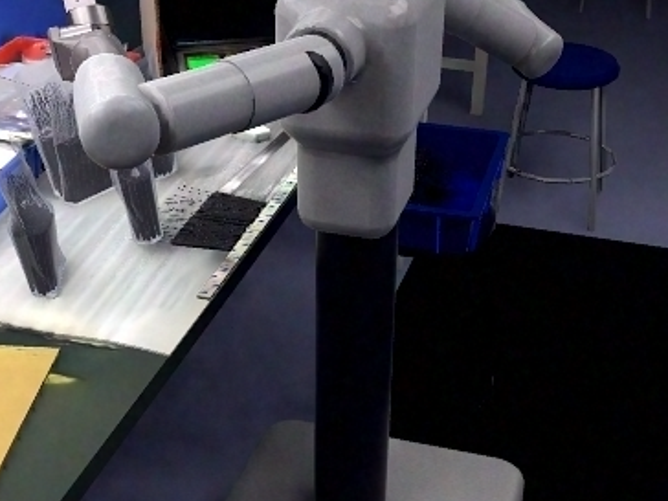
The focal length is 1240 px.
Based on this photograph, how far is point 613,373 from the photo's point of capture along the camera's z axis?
3.068 m

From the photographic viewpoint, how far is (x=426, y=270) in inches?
138.18

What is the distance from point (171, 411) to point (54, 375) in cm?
121.3

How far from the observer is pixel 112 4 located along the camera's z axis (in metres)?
3.159

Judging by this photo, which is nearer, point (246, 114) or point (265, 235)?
point (246, 114)

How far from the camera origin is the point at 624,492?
2.663m

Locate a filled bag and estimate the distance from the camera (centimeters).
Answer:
(145, 210), 195.8 centimeters

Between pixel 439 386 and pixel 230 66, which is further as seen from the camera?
pixel 439 386

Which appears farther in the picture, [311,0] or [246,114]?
[311,0]

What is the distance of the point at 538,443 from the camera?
110.78 inches

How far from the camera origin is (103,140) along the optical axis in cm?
134.3

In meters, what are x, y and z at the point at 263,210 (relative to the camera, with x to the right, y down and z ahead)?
(-0.122, -0.070, 2.148)

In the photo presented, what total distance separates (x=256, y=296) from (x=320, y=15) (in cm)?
182.0

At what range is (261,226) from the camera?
209.3 cm

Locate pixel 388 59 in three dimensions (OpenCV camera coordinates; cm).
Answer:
(7.2, -25.3, 165.9)

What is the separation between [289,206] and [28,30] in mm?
1015

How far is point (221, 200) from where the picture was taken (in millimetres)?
2168

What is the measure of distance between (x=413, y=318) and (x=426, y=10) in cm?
165.5
